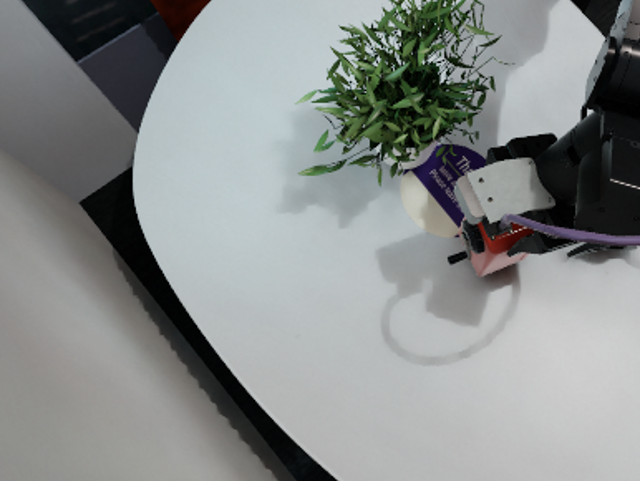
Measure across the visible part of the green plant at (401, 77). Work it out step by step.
True size ≈ 13.8 cm
Edge pixels: (353, 51), (472, 117)
Size in pixels = √((472 − 353)² + (117 − 51)²) = 136 px
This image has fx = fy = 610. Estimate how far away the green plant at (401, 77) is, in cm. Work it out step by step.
Distance from the camera = focal length × true size / size in pixels = 610 × 13.8 / 136 = 61.9 cm
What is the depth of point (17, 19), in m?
0.731
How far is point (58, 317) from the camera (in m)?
0.552
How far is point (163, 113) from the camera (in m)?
0.824
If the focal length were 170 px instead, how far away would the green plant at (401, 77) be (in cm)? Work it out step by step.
Distance from the camera = focal length × true size / size in pixels = 170 × 13.8 / 136 = 17.2 cm
